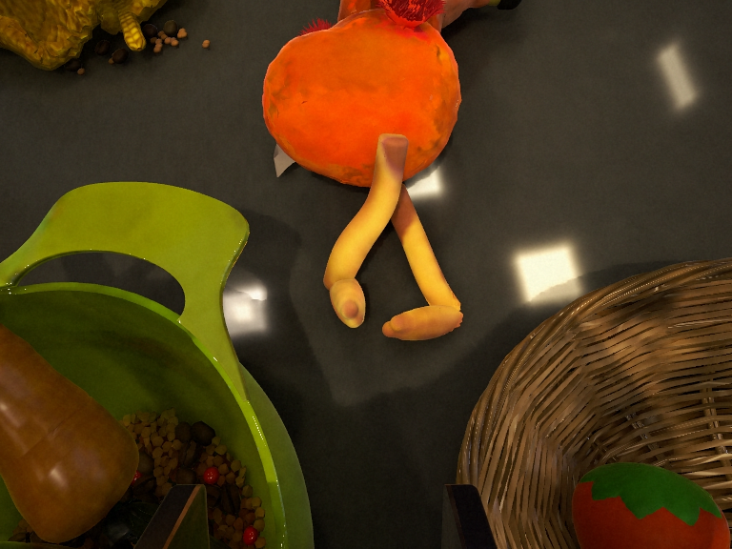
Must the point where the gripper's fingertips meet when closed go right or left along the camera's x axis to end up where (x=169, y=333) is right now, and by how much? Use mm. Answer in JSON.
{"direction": "left", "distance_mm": 68}

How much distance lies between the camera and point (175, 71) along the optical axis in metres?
0.319

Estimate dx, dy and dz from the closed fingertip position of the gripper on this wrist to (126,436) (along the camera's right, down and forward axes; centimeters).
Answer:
(-7.3, -0.1, 5.4)

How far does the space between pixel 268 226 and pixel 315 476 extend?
12.6cm

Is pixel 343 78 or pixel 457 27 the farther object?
pixel 457 27

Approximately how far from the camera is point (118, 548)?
0.166m

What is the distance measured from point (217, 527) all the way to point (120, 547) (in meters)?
0.049

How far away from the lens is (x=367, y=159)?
0.711 ft

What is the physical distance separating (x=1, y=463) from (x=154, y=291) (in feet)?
0.396

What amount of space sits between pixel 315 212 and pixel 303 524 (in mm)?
159

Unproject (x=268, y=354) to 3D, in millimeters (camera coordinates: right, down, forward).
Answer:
(-47, 38, 247)

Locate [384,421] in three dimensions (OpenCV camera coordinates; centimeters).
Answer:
(0.8, 6.5, 22.7)

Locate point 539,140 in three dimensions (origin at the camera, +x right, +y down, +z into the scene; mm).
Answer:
(88, -68, 259)

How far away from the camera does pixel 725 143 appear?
24.1 centimetres

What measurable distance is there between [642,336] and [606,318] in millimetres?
24

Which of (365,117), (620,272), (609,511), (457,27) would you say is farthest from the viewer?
(457,27)

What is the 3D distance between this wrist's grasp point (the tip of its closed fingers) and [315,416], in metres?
0.110

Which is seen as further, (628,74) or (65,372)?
(628,74)

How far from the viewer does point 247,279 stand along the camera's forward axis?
26.2cm

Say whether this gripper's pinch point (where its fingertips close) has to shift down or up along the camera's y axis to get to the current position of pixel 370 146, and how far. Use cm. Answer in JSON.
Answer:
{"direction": "up", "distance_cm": 10.9}

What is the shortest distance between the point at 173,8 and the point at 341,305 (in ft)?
0.840

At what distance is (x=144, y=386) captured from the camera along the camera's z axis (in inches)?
9.01

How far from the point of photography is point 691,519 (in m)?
0.152

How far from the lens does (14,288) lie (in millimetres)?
179

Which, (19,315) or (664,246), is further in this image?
(664,246)

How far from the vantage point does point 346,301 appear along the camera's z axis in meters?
0.209

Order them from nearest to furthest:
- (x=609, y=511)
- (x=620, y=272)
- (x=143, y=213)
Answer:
(x=609, y=511) < (x=143, y=213) < (x=620, y=272)
